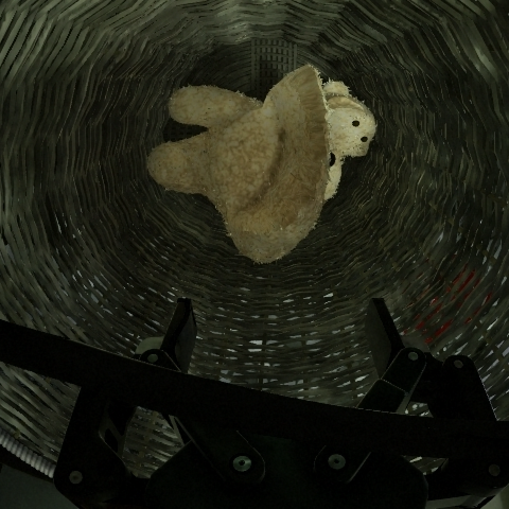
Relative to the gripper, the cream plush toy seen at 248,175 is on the left.
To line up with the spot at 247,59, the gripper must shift left.
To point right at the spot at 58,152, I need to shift 12 centimetres left and 8 centimetres up.
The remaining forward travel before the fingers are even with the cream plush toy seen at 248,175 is 9 centimetres.
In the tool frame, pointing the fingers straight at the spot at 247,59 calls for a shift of 3 centimetres left and 13 centimetres up.
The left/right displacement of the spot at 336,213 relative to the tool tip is 6 centimetres right.
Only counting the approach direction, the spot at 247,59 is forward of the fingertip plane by 16 centimetres.
